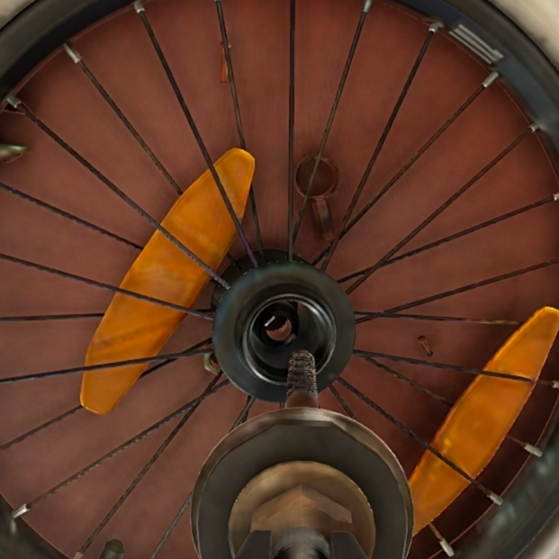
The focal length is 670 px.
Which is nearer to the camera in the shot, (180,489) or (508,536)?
(508,536)

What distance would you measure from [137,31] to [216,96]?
0.148ft

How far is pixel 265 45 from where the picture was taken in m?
0.31

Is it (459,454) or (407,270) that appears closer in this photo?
(459,454)

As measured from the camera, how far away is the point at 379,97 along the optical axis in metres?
0.32

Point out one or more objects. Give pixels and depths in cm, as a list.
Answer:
- reddish-brown ring clamp [322,214]: 31.8 cm

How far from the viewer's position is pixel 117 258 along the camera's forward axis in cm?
31.6

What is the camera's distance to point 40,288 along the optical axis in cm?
31.4

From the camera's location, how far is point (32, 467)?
32.7 centimetres

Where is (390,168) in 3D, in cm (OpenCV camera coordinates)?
(5.4, -5.4, 32.7)

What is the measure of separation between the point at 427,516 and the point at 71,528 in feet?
0.57

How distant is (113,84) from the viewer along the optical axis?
30.4 cm

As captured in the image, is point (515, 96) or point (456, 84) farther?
point (456, 84)

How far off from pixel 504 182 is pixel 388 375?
114 millimetres

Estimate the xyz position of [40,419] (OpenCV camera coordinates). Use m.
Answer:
(-0.115, 0.067, 0.324)

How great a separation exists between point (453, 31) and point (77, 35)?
6.11 inches

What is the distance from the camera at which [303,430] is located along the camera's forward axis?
0.12 m

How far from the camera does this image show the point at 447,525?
14.21 inches
